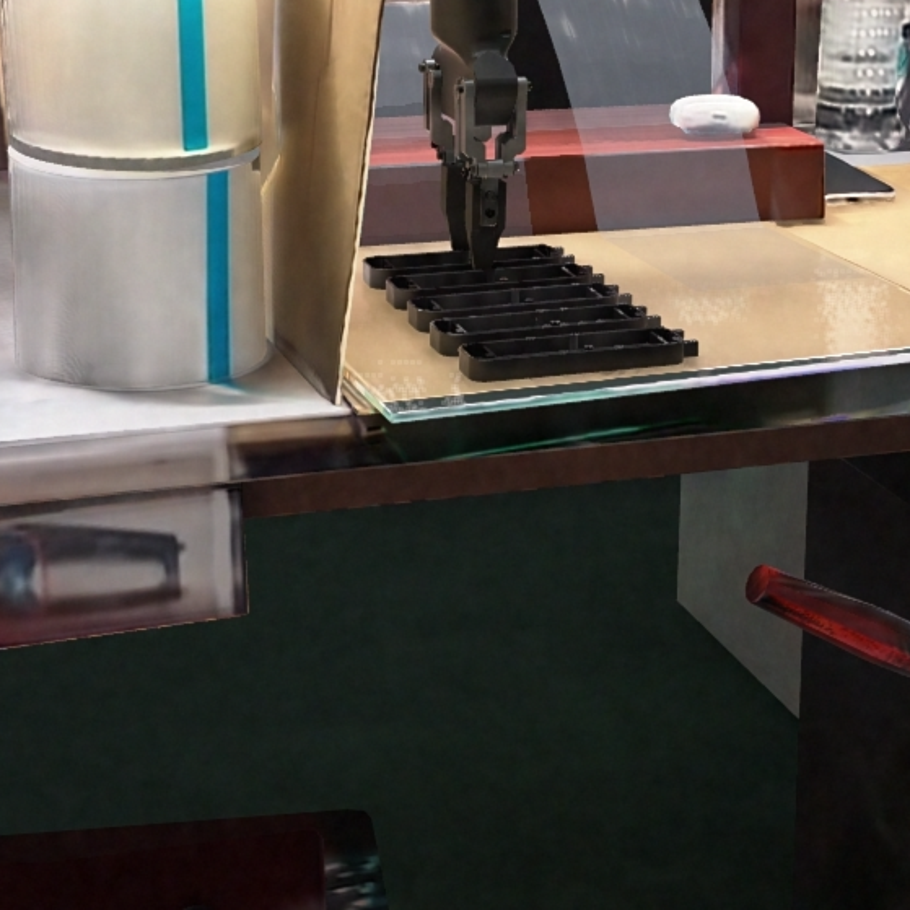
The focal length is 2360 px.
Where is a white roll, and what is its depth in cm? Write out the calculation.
Pixel: (85, 238)
Endpoints: (11, 269), (263, 261)
Apparent size = √((263 − 11)² + (269 − 261)²) = 252 px
Physical size ≈ 12.8 cm
Depth = focal length × physical size / apparent size = 2360 × 12.8 / 252 = 119.9 cm
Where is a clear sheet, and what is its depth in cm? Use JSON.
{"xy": [689, 230], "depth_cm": 147.0}
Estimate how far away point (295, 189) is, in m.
1.210
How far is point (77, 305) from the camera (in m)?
1.182
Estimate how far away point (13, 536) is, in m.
1.136
